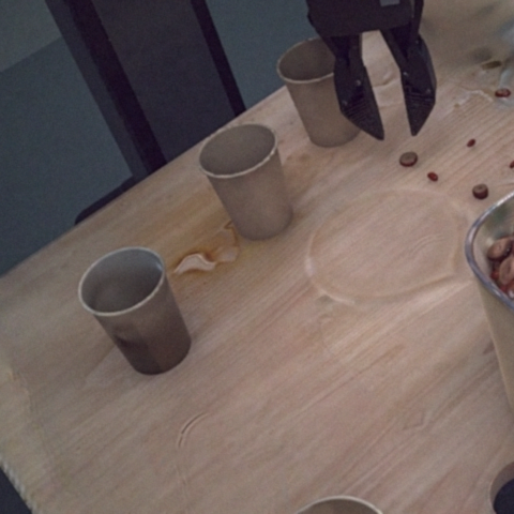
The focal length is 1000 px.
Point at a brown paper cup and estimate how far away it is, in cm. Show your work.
Position in the image: (244, 185)
Edge pixels: (224, 128), (285, 229)
Size in the image = sqrt((285 - 224)^2 + (229 - 128)^2) = 118 px
Actual size: about 10.2 cm
Distance = focal length * actual size / size in the image = 1000 * 10.2 / 118 = 86.4 cm
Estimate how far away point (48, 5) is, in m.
1.10
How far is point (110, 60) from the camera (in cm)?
108.8
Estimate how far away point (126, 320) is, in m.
0.74
